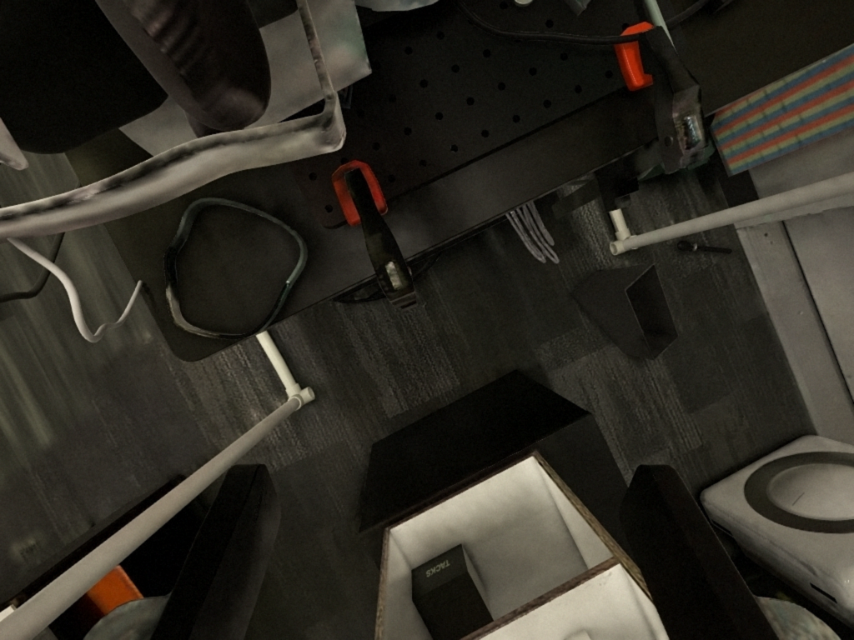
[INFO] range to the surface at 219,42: 12cm.
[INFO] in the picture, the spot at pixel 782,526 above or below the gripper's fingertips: Below.
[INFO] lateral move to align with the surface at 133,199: Left: 11cm.
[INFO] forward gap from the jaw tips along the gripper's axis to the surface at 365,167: 23cm.
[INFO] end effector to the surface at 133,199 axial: 7cm.
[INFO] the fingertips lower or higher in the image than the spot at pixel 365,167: Lower.
